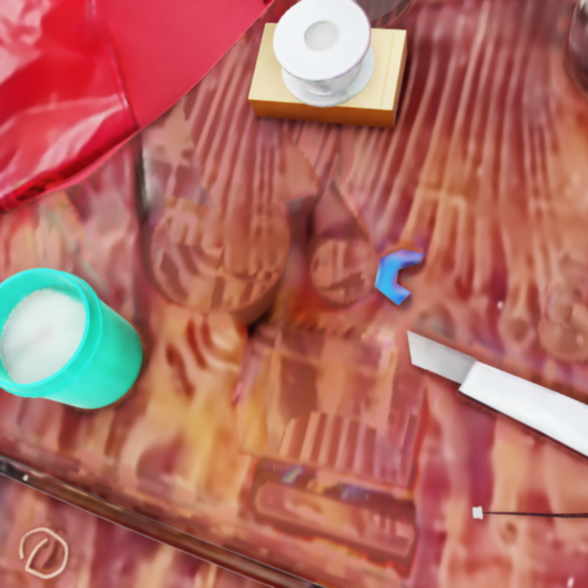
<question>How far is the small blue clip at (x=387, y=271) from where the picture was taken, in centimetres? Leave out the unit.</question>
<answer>36.6</answer>
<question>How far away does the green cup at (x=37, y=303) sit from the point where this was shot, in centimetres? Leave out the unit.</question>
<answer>34.0</answer>
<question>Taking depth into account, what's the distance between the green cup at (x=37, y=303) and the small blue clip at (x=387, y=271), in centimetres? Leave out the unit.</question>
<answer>18.7</answer>
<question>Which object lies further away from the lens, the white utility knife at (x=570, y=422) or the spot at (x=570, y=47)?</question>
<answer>spot at (x=570, y=47)</answer>
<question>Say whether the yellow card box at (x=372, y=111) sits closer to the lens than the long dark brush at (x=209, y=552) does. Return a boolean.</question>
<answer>false</answer>
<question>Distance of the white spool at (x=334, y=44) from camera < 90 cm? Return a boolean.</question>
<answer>true</answer>
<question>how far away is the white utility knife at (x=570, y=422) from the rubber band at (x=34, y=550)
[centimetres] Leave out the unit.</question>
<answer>28.3</answer>
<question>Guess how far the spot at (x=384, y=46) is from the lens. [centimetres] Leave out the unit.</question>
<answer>39.1</answer>
